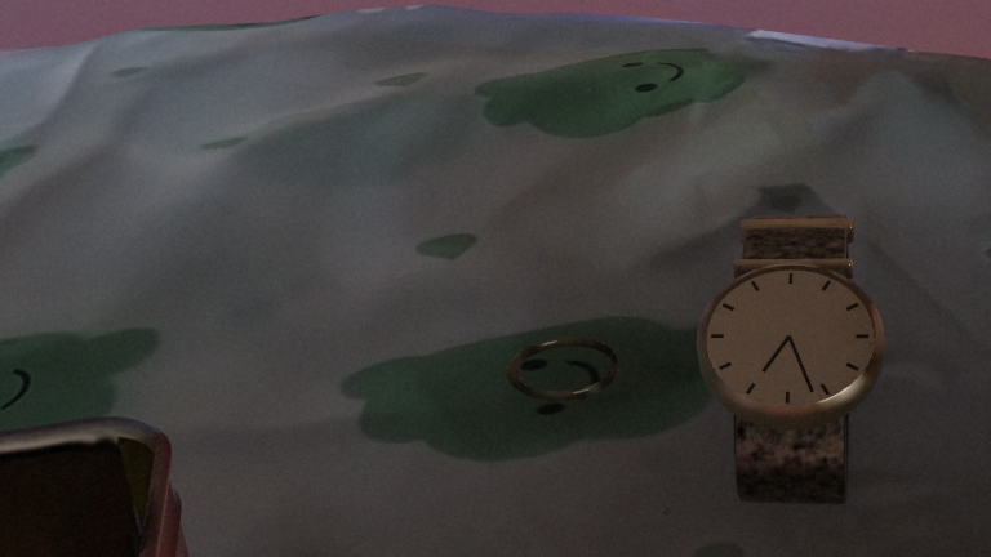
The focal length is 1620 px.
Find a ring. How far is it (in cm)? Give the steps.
Location: (538, 393)
Edge pixels: (507, 369), (619, 369)
Span in the image = 619 − 507 = 112 px
Real span ≈ 2.0 cm
Distance = focal length × real span / span in the image = 1620 × 2.0 / 112 = 28.9 cm
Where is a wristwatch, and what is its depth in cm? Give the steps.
Location: (789, 400)
Edge pixels: (698, 359), (883, 359)
Span in the image = 883 − 698 = 185 px
Real span ≈ 2.6 cm
Distance = focal length × real span / span in the image = 1620 × 2.6 / 185 = 22.8 cm
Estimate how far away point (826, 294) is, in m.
0.239
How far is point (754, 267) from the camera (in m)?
0.248
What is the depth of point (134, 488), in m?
0.217
